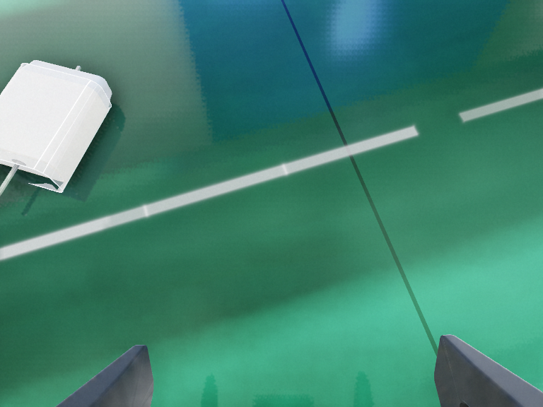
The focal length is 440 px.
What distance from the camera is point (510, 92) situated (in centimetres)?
20.8

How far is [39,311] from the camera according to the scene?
0.170 meters

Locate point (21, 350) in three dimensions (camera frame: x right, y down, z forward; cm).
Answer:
(-9.3, 5.5, 16.4)

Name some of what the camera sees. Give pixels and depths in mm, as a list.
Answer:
- white rounded box [32, 107]: 186 mm

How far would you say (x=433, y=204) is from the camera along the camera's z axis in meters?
0.185

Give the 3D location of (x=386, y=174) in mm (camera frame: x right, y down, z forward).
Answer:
(50, -13, 192)

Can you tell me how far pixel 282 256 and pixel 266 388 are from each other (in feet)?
0.162

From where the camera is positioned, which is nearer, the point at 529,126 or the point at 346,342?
the point at 346,342

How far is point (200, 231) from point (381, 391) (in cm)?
9.1

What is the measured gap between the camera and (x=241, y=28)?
0.751 feet

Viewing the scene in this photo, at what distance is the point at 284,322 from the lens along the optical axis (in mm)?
166

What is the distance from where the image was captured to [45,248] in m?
0.181

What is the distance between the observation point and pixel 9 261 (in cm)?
17.9

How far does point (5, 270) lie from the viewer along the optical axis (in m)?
0.177

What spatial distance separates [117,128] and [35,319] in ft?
0.292

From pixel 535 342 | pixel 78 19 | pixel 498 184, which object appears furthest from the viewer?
pixel 78 19

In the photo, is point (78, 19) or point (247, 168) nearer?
point (247, 168)

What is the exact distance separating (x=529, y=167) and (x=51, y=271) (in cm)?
20.5
